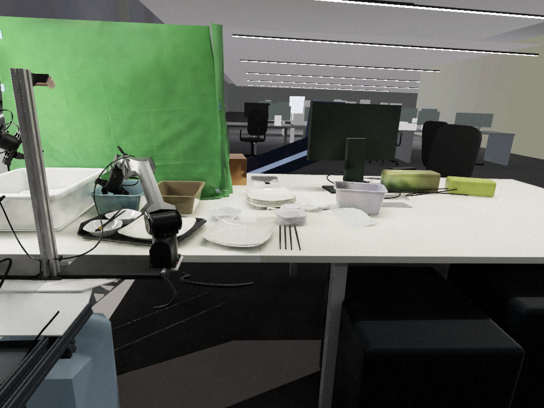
1. Of the white dish located at (288, 210) and the white plate located at (261, 195), which is a longer way from the camera?
the white plate
2. Which one's nearer, the point at (280, 291) or the point at (69, 58)?
the point at (69, 58)
3. Which has the lower depth value, the point at (11, 137) or the light grey box located at (365, 192)?
the point at (11, 137)
4. When you look at this picture and think about how far things are from the camera, which would you say is nearer, the point at (246, 231) or the point at (177, 336)?
the point at (246, 231)
5. How far off is the point at (138, 107) from whoever took this picture? No need to be exact. Don't use digits.
one hundred sixty-eight centimetres
6. How far from the camera would you say the point at (329, 232) is? No need to be exact. Don't use digits.
one hundred thirty-nine centimetres
